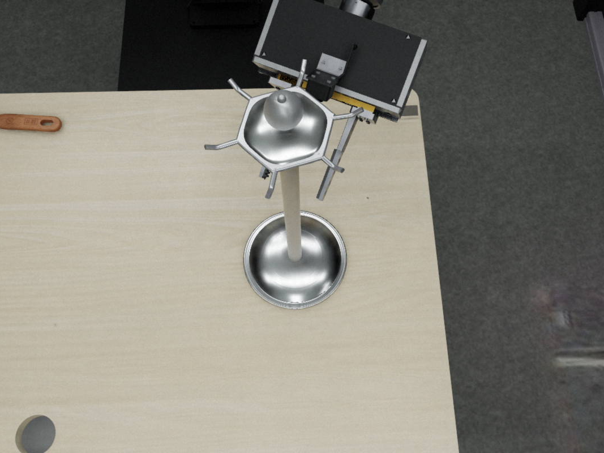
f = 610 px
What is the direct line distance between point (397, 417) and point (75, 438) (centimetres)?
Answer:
42.1 cm
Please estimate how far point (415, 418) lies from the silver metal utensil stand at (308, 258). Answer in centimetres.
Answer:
26.0 cm
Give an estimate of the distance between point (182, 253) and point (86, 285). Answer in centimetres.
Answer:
14.0 cm
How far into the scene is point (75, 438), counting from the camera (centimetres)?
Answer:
80.4 cm
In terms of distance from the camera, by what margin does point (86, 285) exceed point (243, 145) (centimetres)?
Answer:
36.6 cm
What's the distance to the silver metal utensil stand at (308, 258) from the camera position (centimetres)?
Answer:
86.5 cm
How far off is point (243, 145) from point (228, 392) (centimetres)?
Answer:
42.7 cm
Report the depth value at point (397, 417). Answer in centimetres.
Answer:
80.6 cm
